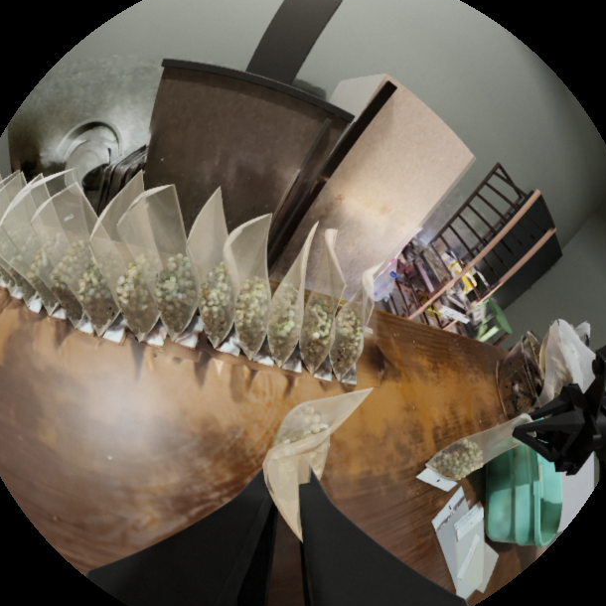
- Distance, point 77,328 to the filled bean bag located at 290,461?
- The distance is about 24.7 centimeters.
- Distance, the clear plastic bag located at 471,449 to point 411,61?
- The distance is about 181.3 centimeters.
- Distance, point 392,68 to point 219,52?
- The distance is about 102.5 centimeters.
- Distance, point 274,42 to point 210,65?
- The distance is about 41.0 centimeters.
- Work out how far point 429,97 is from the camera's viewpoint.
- 97.7 centimeters or so.
